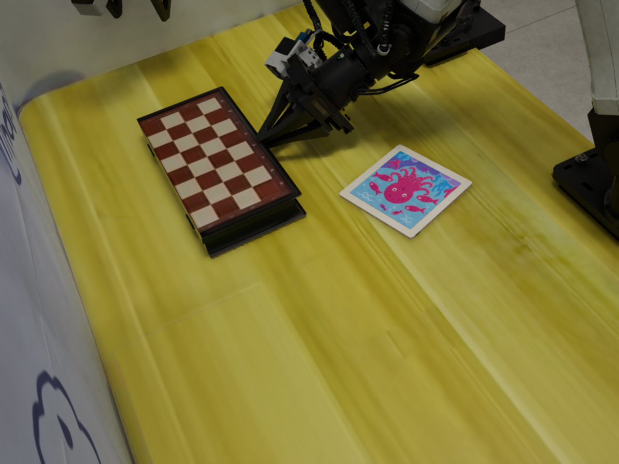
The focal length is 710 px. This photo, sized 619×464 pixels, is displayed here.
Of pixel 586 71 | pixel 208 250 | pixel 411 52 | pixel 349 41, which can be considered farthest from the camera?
pixel 586 71

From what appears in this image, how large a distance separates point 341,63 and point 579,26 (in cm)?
172.6

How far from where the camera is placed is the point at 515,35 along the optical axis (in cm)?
227.6

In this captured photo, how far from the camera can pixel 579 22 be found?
2279mm

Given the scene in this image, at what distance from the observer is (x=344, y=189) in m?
0.85

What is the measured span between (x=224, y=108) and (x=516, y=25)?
5.482 feet

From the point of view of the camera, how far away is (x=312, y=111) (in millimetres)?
819

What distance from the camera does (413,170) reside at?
85.3 cm

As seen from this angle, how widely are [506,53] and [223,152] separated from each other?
5.234 feet

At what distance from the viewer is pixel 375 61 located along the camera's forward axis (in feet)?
2.65

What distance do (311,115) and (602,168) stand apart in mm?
330

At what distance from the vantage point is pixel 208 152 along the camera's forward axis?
869 millimetres

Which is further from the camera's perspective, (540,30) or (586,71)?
(540,30)

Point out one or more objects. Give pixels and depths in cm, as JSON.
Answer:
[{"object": "puzzle tray", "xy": [391, 154], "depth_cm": 87.7}]

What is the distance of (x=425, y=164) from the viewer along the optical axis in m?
0.86

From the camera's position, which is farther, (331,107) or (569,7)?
(569,7)

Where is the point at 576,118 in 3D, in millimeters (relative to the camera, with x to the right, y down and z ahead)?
(740, -314, 1980)

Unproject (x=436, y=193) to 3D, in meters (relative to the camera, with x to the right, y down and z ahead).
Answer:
(0.147, -0.045, 0.824)
